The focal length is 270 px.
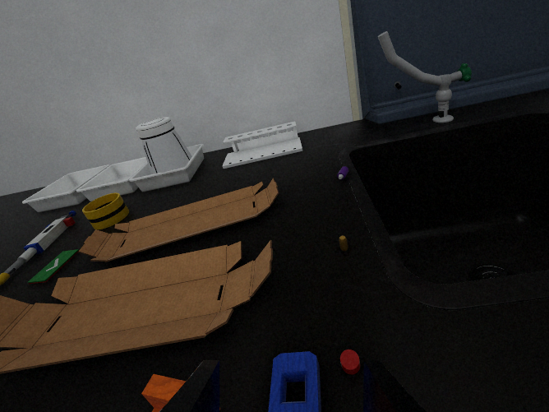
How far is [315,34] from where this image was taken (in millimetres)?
720

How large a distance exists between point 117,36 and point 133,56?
0.210 feet

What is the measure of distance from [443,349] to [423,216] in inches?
23.61

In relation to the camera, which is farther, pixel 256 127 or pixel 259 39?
pixel 256 127

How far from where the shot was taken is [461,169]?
69.6 cm

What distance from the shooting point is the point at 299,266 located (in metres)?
0.41

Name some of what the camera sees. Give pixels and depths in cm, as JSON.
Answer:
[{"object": "cardboard container", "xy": [152, 303], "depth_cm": 42.2}, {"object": "white test tube rack", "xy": [278, 145], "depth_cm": 81.2}, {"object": "brown cardboard", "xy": [149, 236], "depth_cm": 57.6}]

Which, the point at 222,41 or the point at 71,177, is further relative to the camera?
the point at 71,177

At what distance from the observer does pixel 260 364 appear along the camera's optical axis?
12.27 inches

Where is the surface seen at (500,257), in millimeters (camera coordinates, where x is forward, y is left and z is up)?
(686, -587, -122)

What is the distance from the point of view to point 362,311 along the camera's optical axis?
1.070 feet

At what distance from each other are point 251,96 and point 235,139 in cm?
15.5

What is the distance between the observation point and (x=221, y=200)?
61.5 cm

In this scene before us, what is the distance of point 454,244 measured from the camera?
751mm

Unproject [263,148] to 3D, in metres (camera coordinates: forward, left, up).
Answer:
(0.825, 0.029, 0.194)

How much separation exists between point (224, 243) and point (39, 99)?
35.37 inches

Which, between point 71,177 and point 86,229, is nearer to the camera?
point 86,229

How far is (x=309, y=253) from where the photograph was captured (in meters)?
0.42
